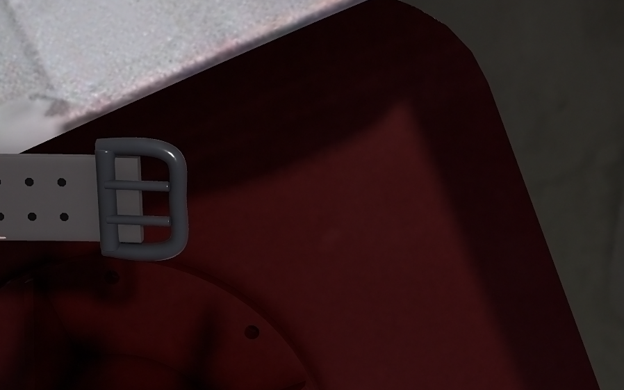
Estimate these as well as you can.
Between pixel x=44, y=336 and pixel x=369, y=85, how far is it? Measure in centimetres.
22.8
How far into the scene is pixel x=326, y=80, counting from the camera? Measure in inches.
17.4
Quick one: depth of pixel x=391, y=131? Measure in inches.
17.6
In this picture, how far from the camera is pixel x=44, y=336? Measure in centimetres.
45.7
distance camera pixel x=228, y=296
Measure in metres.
0.470
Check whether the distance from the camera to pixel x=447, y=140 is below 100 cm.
yes
